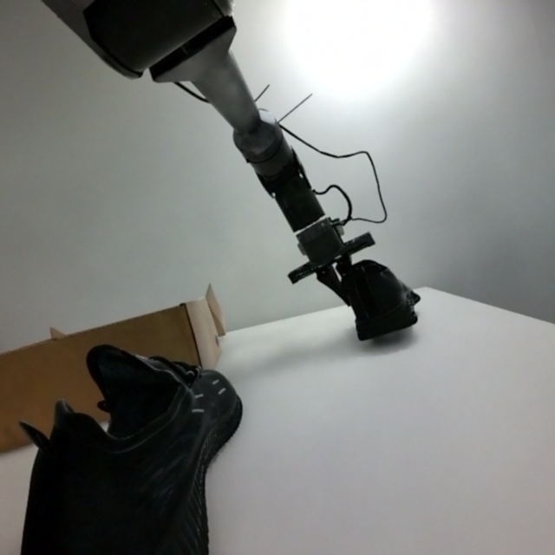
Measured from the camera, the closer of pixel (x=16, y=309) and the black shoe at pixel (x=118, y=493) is the black shoe at pixel (x=118, y=493).
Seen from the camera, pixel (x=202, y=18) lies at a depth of 17.6cm.
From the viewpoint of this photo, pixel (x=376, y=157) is 74.8cm away.
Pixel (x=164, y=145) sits 87.4cm from the camera.
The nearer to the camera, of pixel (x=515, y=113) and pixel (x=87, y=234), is pixel (x=515, y=113).
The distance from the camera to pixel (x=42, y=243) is 99.9cm.
